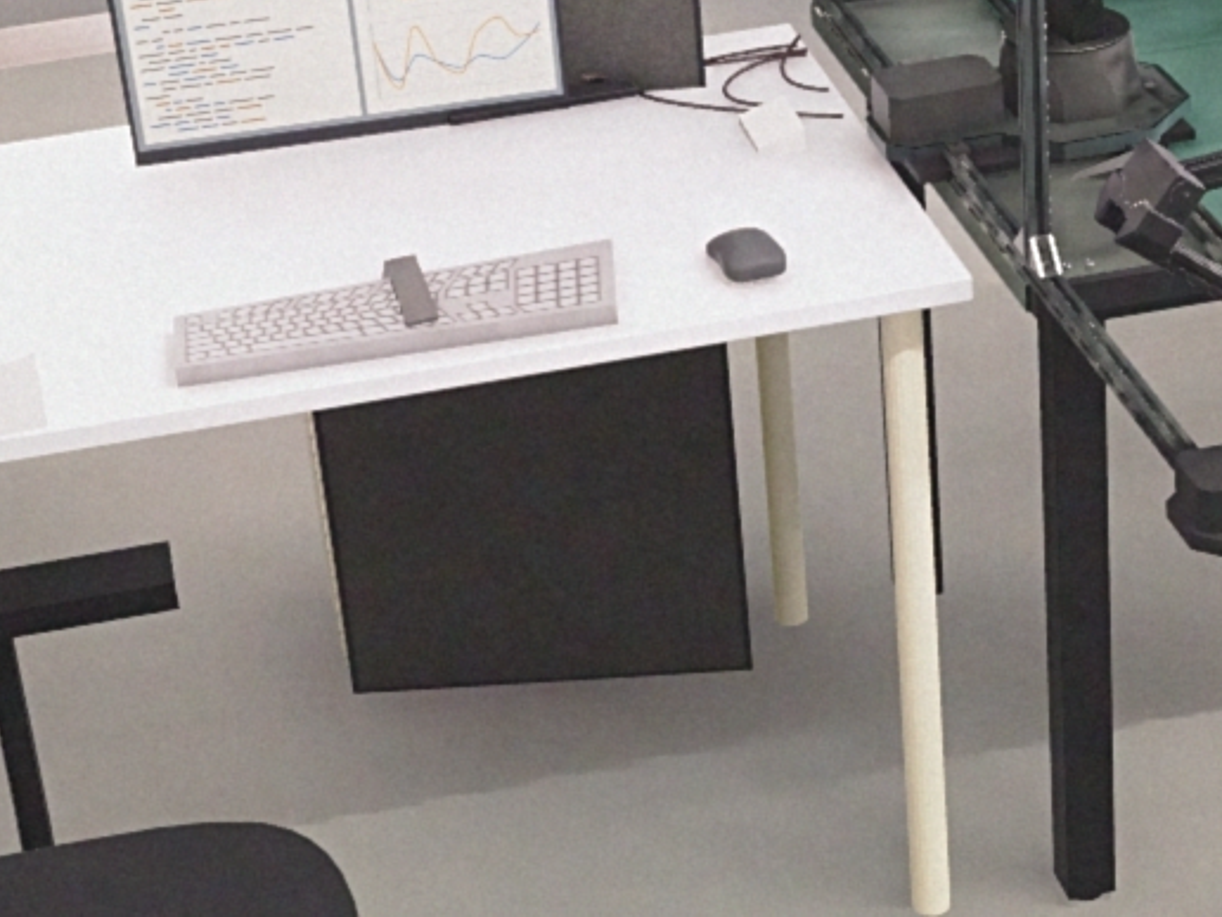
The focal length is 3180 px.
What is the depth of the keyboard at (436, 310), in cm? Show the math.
Actual size ≈ 39.9 cm
Edges: (175, 354), (615, 281)
Size in the image = √((615 − 175)² + (354 − 281)²) = 446 px
Distance from the camera = focal length × actual size ÷ size in the image = 3180 × 39.9 ÷ 446 = 284.5 cm
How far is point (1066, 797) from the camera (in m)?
3.13
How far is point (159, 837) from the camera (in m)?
2.60
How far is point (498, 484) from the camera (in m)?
3.53
